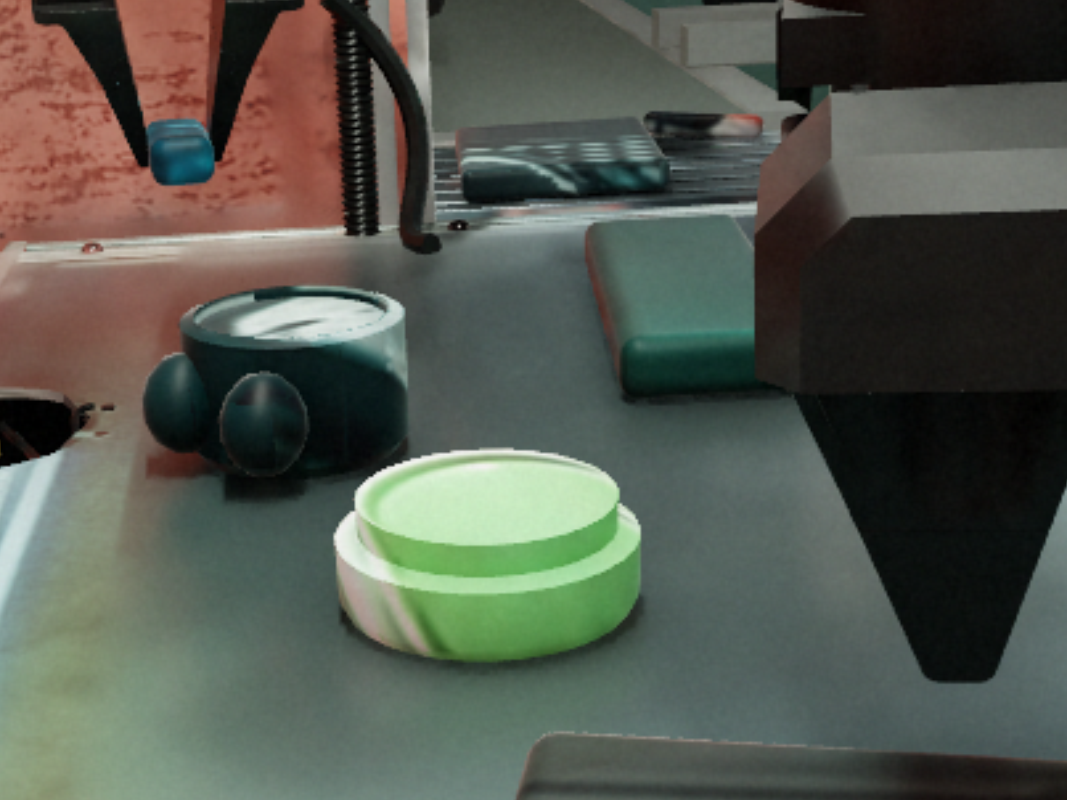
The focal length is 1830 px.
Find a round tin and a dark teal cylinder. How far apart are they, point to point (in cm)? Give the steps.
Round tin: at (475, 560), depth ≈ 46.7 cm
Dark teal cylinder: at (266, 417), depth ≈ 57.1 cm
Gap across the image ≈ 7.8 cm
Depth gap = 57.1 - 46.7 = 10.4 cm
Distance = √(gap across the image² + depth gap²) = √(7.8² + 10.4²) = 13.0 cm
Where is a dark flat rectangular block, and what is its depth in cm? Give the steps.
Pixel: (546, 154)
Edge pixels: (458, 164), (661, 151)
Apparent span = √((661 - 458)² + (164 - 151)²) = 203 px
Actual span ≈ 11.5 cm
Depth = focal length · actual span / apparent span = 1830 · 11.5 / 203 = 103.7 cm
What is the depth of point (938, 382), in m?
0.22
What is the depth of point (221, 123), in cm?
68.9
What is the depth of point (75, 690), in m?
0.47
